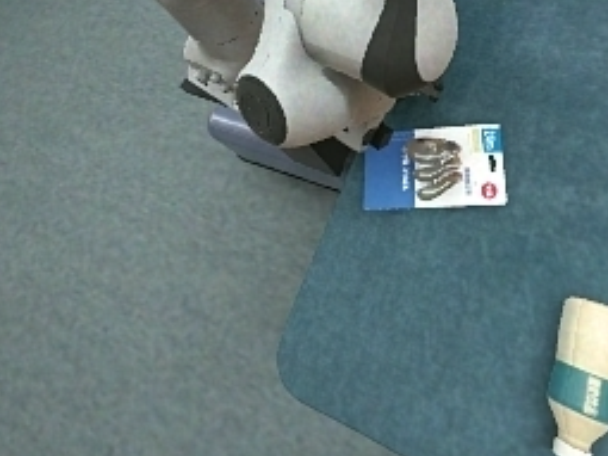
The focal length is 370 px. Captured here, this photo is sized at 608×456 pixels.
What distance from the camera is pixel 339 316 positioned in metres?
0.54

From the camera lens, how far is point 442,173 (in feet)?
1.64

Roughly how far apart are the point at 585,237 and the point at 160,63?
6.122 feet

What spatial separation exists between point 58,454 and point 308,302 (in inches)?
54.28

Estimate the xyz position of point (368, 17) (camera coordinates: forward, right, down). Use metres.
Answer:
(0.243, 0.049, -0.155)

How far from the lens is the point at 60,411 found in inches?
62.58

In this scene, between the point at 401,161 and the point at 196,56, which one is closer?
the point at 401,161

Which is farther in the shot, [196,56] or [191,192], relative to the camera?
[191,192]

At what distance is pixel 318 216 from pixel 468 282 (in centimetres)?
89.9

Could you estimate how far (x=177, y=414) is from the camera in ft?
4.68

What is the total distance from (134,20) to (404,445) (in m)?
2.16

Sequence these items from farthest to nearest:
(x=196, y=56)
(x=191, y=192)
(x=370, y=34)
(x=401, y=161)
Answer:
(x=191, y=192) → (x=196, y=56) → (x=401, y=161) → (x=370, y=34)

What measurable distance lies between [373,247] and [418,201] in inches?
3.65

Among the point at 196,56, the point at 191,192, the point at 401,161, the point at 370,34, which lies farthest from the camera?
the point at 191,192

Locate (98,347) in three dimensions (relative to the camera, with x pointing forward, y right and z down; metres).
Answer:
(1.587, -0.664, 0.371)

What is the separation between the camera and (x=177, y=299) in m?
1.51

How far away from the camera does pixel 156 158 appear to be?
5.497ft

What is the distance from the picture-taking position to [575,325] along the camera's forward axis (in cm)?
38.2

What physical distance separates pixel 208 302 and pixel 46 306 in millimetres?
666

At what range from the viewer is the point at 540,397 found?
0.43m

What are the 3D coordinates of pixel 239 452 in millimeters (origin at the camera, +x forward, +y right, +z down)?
(1325, -149, 634)

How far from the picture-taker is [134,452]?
1.46 m
